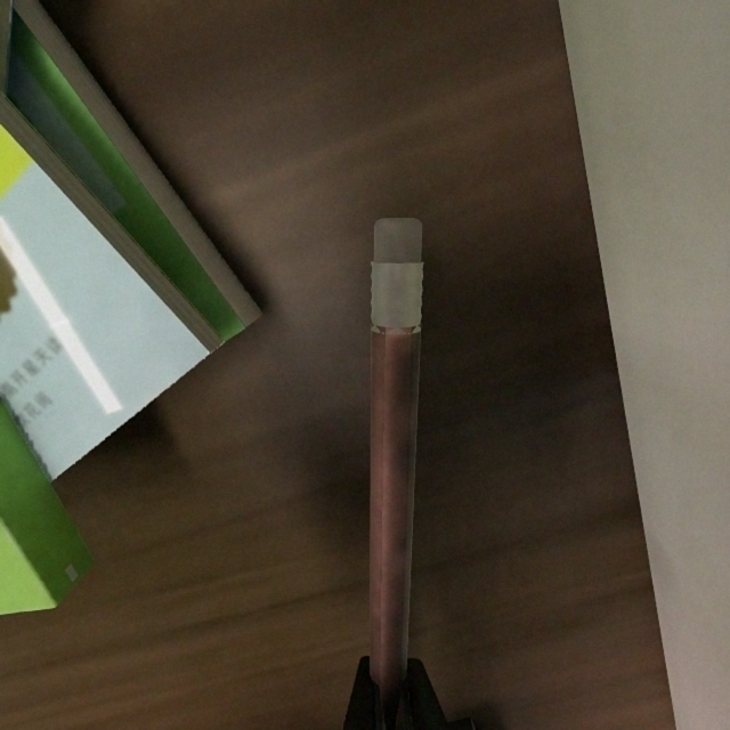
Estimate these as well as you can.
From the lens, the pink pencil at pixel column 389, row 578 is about 7 centimeters away.
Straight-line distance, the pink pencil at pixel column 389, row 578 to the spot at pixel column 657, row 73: 11 centimeters.
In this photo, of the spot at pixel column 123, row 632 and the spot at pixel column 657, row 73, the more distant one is the spot at pixel column 123, row 632.
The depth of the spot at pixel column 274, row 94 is 11 centimeters.
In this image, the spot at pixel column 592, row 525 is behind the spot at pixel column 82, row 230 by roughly 8 centimeters.
